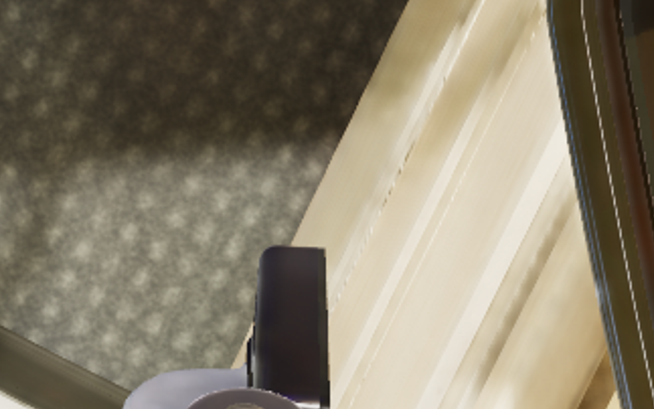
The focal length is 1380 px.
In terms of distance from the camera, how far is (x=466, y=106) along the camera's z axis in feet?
1.882

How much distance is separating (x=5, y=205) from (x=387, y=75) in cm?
34.3

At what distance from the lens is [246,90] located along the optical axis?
104.2cm

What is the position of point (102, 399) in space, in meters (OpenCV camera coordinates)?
(-0.169, 0.147, 1.042)

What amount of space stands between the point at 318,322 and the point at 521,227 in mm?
284

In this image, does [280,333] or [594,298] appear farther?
[594,298]

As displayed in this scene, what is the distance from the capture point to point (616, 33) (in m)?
0.274

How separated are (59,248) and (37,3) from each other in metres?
0.187

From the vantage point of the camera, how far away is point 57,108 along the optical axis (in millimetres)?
1036

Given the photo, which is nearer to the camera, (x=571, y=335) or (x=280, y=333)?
(x=280, y=333)

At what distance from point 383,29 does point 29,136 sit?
0.919 feet

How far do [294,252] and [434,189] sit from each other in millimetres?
411

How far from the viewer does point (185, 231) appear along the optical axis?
1.057 meters

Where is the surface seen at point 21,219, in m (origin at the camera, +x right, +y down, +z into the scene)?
(-0.233, 0.012, 1.049)

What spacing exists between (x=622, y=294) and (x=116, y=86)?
802 mm

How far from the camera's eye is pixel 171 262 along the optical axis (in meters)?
1.060

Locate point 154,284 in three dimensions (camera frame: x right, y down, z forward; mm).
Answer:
(-132, 61, 1063)

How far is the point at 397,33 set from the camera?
921 mm

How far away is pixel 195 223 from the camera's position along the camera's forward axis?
1.056 metres

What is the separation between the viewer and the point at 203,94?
104.0 centimetres
